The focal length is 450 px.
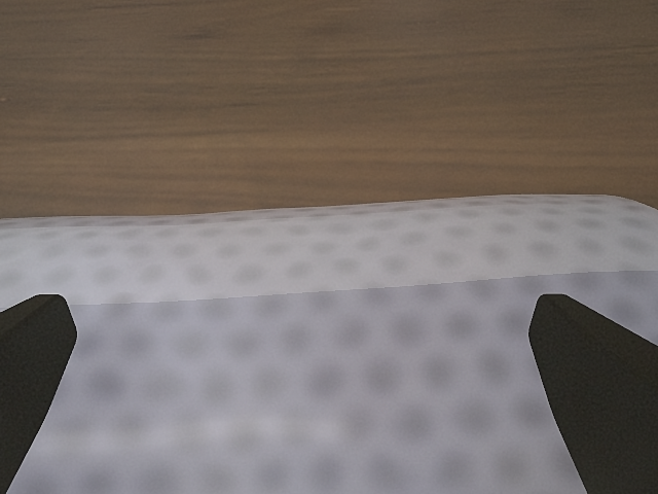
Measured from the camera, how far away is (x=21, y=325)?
0.07 metres

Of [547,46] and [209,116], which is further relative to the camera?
[547,46]

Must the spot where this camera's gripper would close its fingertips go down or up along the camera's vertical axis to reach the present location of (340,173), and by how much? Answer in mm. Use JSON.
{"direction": "up", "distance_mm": 53}

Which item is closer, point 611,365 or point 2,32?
point 611,365

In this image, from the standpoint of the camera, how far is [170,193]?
0.24 meters

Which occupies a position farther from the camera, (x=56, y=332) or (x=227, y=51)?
(x=227, y=51)

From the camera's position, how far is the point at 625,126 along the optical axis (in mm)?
257

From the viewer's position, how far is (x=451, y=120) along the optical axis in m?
0.26

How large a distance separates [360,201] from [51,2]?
25.8 centimetres

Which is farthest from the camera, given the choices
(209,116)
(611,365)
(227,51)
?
(227,51)

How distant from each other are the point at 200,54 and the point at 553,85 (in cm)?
21.9

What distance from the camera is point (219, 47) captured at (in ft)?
0.94

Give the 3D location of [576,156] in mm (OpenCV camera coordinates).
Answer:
(137, -50, 248)

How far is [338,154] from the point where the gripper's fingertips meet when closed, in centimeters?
17.9

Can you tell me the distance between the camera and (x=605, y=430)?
0.206 feet

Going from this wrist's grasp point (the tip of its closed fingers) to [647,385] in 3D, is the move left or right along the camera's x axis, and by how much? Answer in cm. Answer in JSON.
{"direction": "right", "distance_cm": 4.4}

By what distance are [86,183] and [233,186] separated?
8.0cm

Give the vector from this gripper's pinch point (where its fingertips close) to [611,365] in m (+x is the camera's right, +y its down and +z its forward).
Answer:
(0.043, 0.003, -0.022)

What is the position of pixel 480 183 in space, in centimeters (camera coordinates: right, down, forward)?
(8.2, -3.4, 24.2)

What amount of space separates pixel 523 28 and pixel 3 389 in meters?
0.33

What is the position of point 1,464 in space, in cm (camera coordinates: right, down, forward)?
(-4.9, 3.2, 6.6)

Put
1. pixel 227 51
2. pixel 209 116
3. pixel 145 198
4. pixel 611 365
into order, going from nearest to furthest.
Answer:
pixel 611 365 → pixel 145 198 → pixel 209 116 → pixel 227 51

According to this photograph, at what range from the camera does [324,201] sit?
23.8cm

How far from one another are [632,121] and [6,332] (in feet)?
1.01

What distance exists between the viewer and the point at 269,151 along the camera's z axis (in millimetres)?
251

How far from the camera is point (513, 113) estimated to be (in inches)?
10.29

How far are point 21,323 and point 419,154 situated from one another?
0.706ft
